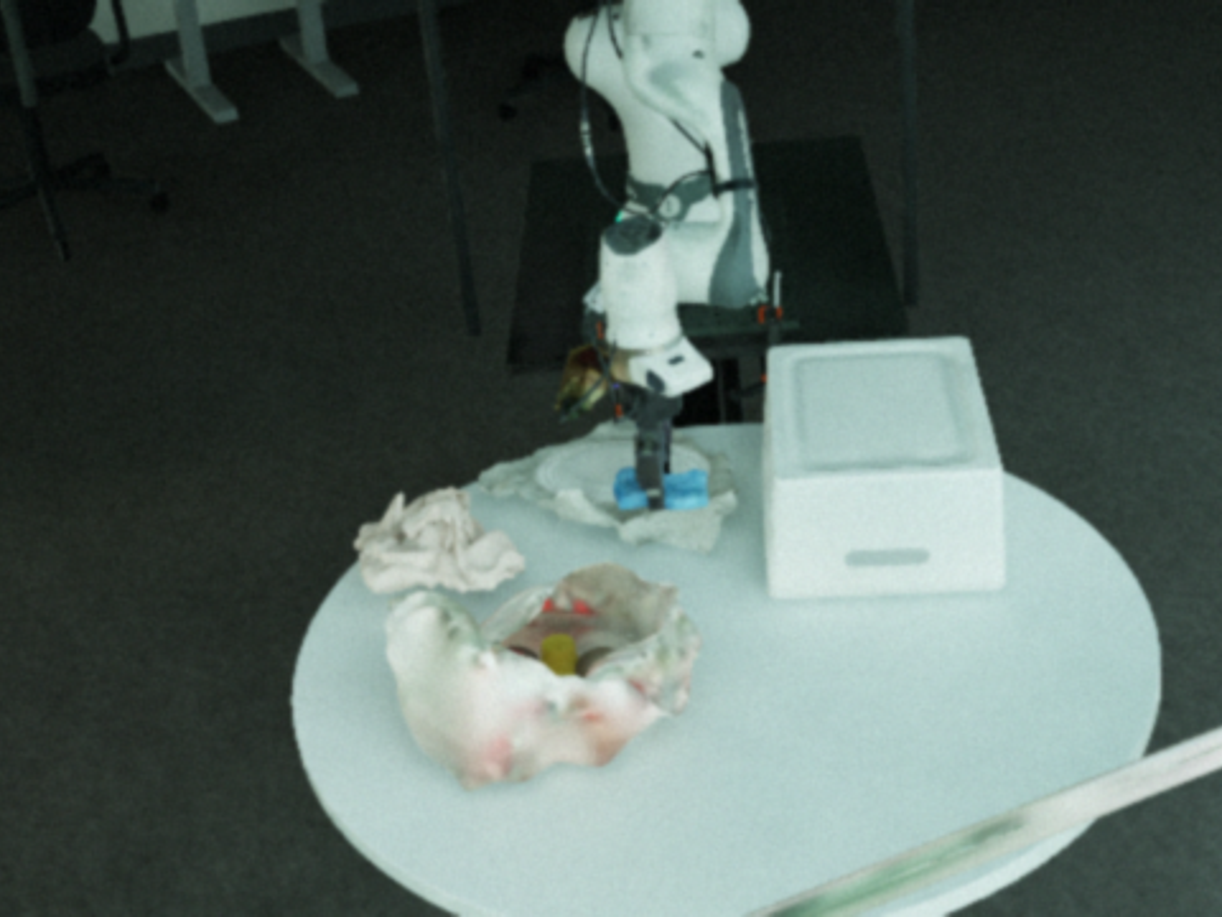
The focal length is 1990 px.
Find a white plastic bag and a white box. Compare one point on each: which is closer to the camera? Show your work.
White plastic bag: at (451, 655), depth ≈ 208.5 cm
White box: at (925, 503), depth ≈ 232.0 cm
Compare the depths: 208.5 < 232.0
Closer: white plastic bag
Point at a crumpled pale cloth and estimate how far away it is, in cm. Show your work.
Location: (431, 528)
Edge pixels: (360, 550), (506, 534)
Size in the image = √((506 - 360)² + (550 - 534)²) = 147 px
True size ≈ 17.9 cm
Depth = focal length · true size / size in the image = 1990 · 17.9 / 147 = 242.3 cm
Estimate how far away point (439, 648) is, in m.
2.103
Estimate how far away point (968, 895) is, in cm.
193.8
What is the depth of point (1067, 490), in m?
4.011
